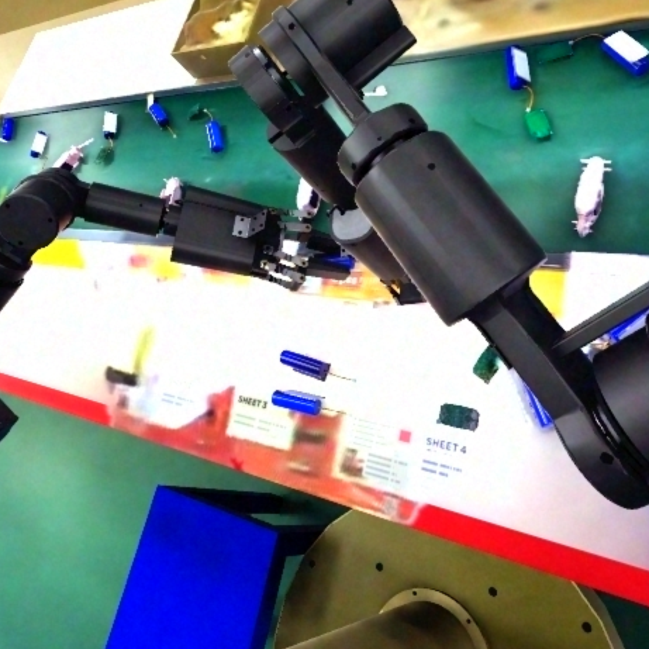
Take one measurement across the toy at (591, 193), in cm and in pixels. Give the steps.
Actual size ≈ 9.5 cm
Edges: (583, 236), (598, 156)
Size in the image = √((598 − 583)² + (236 − 156)²) = 81 px
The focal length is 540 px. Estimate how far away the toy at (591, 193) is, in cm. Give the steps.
Depth = focal length × actual size ÷ size in the image = 540 × 9.5 ÷ 81 = 63.3 cm
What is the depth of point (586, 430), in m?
0.246
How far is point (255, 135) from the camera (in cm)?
94.0
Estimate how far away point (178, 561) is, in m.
1.012
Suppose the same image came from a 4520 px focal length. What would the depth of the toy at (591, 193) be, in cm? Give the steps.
Depth = focal length × actual size ÷ size in the image = 4520 × 9.5 ÷ 81 = 530.1 cm
